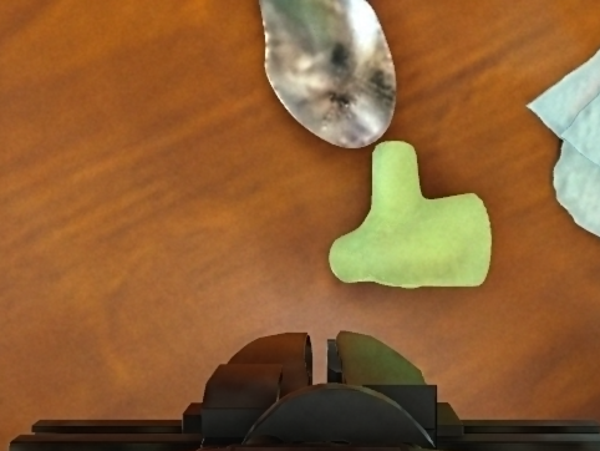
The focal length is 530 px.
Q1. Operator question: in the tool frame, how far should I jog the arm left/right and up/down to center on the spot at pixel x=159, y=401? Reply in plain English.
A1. To line the gripper up with the spot at pixel x=159, y=401 in its own frame, it should move 2.0 inches to the left and 0.7 inches down.

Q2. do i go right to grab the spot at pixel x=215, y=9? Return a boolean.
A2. False

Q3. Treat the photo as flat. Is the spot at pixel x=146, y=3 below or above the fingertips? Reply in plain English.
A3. The spot at pixel x=146, y=3 appears above the fingertips in the photo.

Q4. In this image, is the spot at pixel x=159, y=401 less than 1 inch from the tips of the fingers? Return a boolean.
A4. False

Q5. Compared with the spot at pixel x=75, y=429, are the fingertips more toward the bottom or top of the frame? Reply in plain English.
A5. The fingertips are nearer the top of the frame than the spot at pixel x=75, y=429.

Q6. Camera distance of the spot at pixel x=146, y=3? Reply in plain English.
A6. Roughly 5.5 inches.

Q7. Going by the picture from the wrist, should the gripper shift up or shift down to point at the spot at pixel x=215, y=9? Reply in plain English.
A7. The gripper should go up.

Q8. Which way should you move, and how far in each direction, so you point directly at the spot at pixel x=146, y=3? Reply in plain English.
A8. Move the gripper 1.8 inches to the left and 3.8 inches up.

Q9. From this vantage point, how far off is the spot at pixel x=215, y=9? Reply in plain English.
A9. It's about 5.5 inches away.

